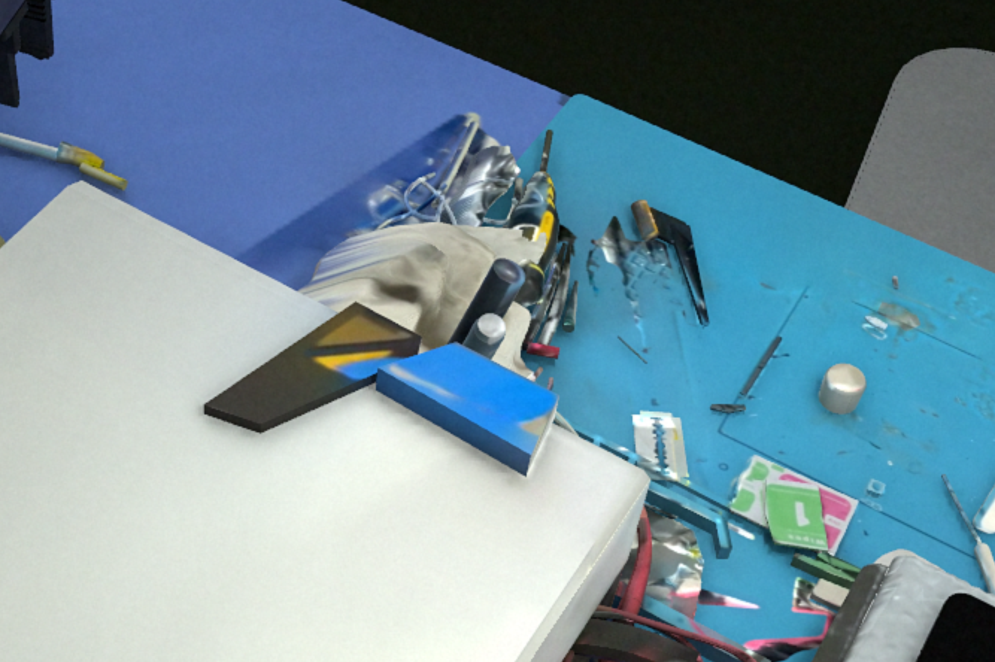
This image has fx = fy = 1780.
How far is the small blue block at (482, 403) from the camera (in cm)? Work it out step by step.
Actual size ~ 6.2 cm
Endpoints: (399, 360), (544, 436)
Apparent size = sqrt((544 - 399)**2 + (436 - 360)**2) = 164 px
Distance from the camera = focal length * actual size / apparent size = 1780 * 6.2 / 164 = 67.3 cm
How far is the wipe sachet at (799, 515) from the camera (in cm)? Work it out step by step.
Actual size ~ 2.6 cm
Endpoints: (765, 515), (823, 515)
Apparent size = 823 - 765 = 58 px
Distance from the camera = focal length * actual size / apparent size = 1780 * 2.6 / 58 = 79.8 cm
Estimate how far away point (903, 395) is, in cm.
83.5
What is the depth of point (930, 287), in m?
0.88
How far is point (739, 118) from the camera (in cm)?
204.8
